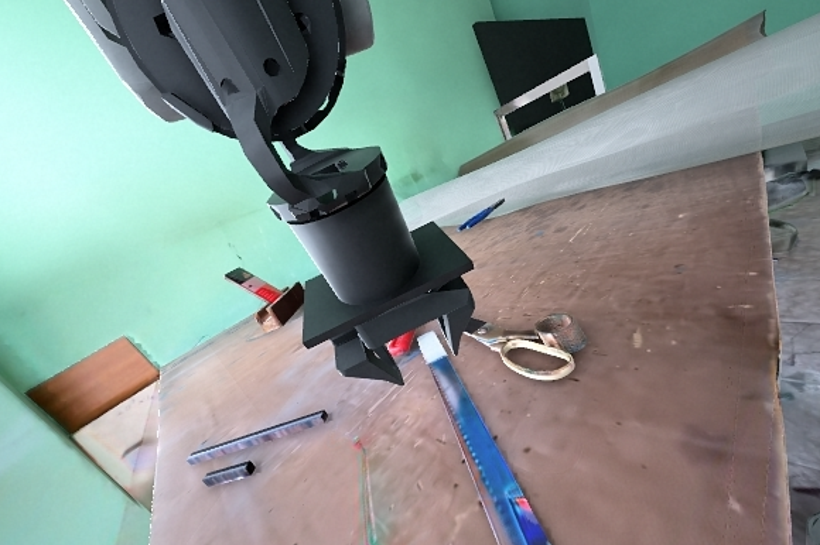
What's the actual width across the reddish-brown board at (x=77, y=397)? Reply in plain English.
It measures about 6.2 inches.
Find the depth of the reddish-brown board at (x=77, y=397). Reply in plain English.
Looks like 31.0 inches.
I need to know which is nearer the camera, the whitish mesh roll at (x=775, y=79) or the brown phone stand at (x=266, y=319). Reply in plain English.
It's the whitish mesh roll.
